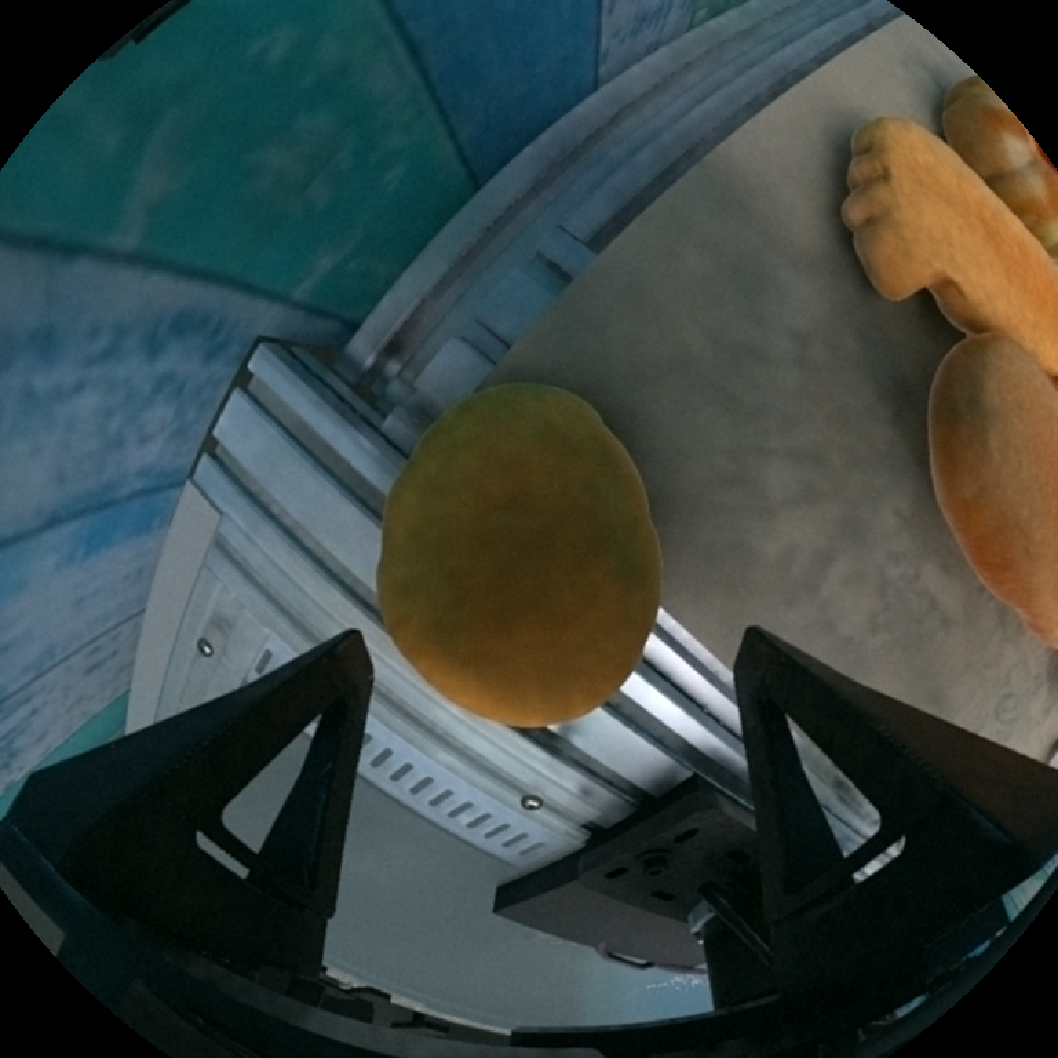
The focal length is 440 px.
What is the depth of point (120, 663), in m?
0.155
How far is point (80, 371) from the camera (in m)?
0.061
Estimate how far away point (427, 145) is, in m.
0.107
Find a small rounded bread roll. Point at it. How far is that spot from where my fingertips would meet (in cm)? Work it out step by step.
Where the fingertips would meet: pixel (553, 655), depth ~ 9.3 cm
Small rounded bread roll: pixel (489, 613), depth ~ 9.1 cm
Ahead = object depth - fingertip depth = 9.1 - 9.3 = -0.2 cm
Right of the fingertips ~ -1.4 cm
Down from the fingertips ~ -1.0 cm
Straight-line distance = sqrt(ahead**2 + right**2 + down**2) = sqrt((-0.2)**2 + (-1.4)**2 + (-1.0)**2) = 1.7 cm
